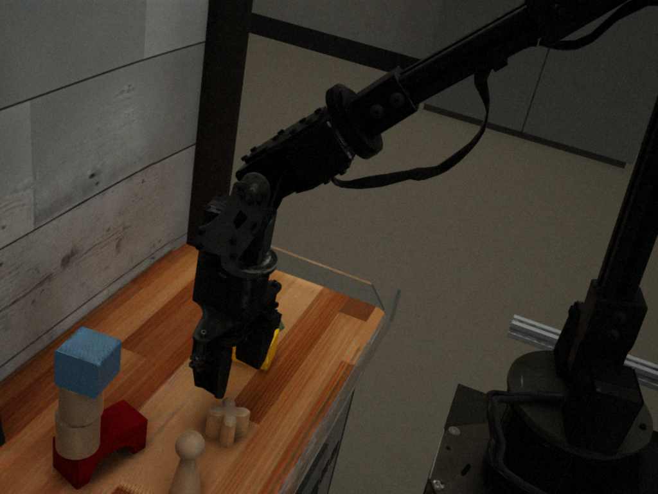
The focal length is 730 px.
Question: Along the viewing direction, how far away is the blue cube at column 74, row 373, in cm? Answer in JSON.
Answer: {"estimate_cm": 45.8}

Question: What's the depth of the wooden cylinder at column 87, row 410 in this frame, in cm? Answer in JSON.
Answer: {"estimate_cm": 47.7}

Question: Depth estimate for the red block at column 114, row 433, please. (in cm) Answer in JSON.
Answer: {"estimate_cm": 52.2}

